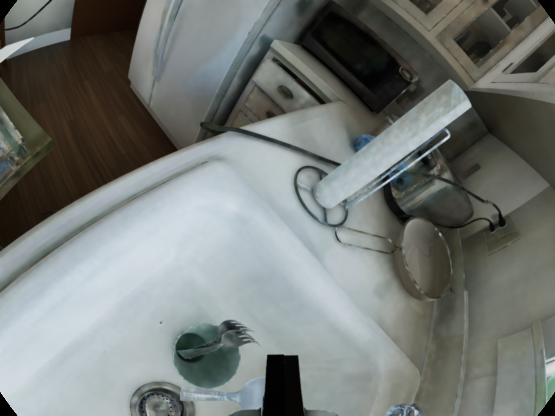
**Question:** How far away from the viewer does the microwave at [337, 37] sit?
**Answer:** 82.9 cm

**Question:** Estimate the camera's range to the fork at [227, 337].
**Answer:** 25.4 cm

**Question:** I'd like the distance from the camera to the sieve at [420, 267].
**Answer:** 46.5 cm

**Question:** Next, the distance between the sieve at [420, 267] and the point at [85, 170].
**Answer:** 154.1 cm

